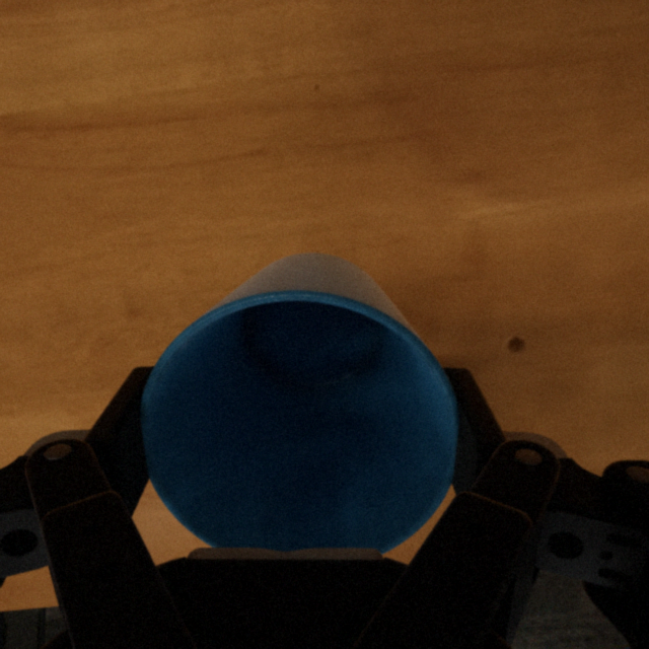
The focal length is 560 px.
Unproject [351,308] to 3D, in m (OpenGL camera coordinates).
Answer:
(0.006, 0.003, -0.121)

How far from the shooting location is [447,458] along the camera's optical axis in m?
0.136

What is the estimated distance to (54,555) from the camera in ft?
0.254

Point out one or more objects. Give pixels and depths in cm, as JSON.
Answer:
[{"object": "light blue cup", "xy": [341, 391], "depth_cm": 21.3}]

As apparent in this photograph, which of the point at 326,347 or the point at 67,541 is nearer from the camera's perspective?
the point at 67,541

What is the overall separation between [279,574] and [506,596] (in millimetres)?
35

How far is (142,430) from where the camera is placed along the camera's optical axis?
0.435ft

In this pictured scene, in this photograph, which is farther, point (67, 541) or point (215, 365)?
point (215, 365)

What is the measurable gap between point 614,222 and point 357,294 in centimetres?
19.9

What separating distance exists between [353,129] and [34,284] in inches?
6.96

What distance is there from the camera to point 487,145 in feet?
0.850

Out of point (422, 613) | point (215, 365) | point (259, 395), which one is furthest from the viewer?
point (259, 395)

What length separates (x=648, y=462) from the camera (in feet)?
0.340

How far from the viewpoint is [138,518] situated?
13.46 inches

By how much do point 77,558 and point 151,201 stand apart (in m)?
0.219

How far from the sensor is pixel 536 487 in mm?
97

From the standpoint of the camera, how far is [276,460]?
0.180m

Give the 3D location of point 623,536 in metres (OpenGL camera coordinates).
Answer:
(0.053, -0.037, -0.099)
